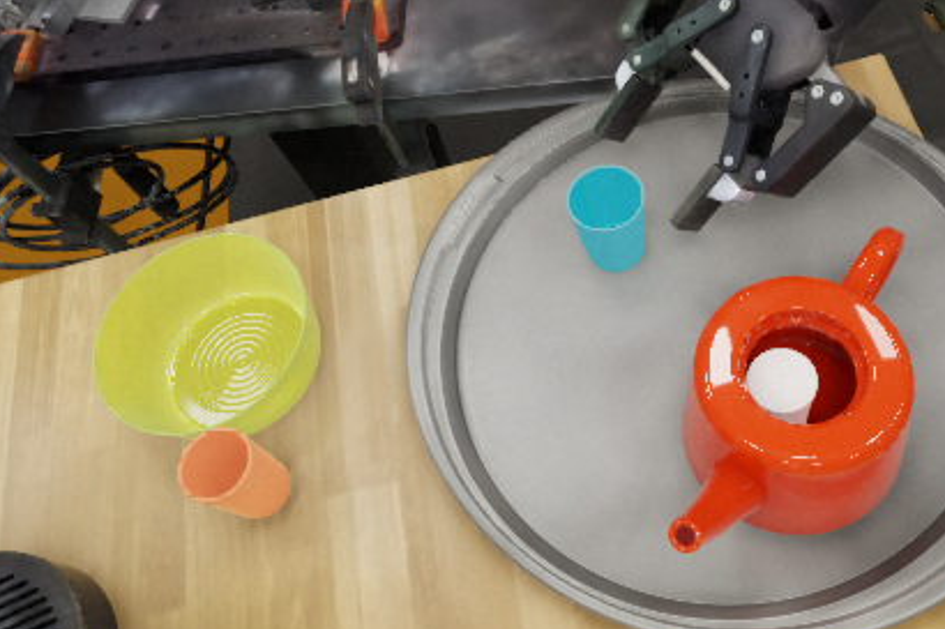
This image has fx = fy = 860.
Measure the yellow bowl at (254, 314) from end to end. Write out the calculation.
Physical size ≈ 12.2 cm
Endpoints: (94, 345), (320, 327)
Apparent size = √((320 − 94)² + (345 − 327)²) = 227 px
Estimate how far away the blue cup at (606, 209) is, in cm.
48.1
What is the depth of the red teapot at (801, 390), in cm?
35.7
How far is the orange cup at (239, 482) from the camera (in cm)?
45.0
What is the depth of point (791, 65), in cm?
39.1
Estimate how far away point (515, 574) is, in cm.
43.3
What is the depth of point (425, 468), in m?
0.46
